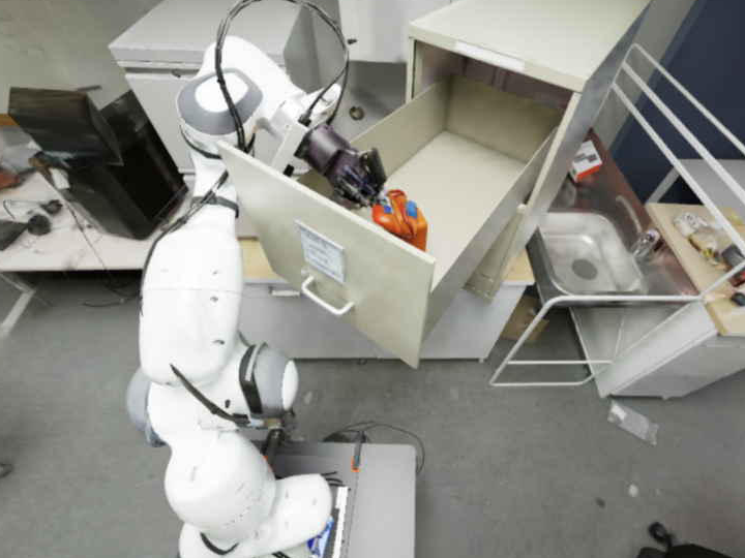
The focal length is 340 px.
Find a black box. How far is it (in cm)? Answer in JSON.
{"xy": [75, 123], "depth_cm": 110.7}
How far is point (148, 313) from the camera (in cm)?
38.9
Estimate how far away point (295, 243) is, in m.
0.53
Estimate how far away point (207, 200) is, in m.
0.53
